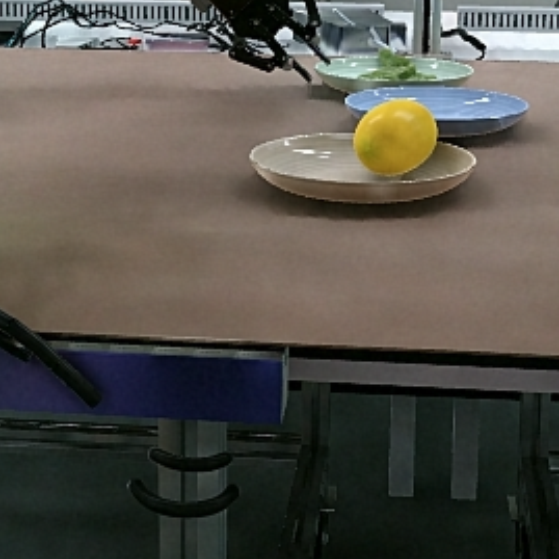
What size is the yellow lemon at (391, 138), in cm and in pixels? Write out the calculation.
Physical span ≈ 8.0 cm
Endpoints: (357, 156), (434, 117)
Span in the image = √((434 − 357)² + (156 − 117)²) = 86 px
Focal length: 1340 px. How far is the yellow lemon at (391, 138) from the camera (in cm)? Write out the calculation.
Depth = focal length × physical span ÷ span in the image = 1340 × 8.0 ÷ 86 = 124.7 cm
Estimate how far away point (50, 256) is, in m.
0.976
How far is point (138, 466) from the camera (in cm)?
230.7
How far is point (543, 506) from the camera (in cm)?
182.9
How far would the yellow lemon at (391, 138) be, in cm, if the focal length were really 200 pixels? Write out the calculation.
Depth = focal length × physical span ÷ span in the image = 200 × 8.0 ÷ 86 = 18.6 cm
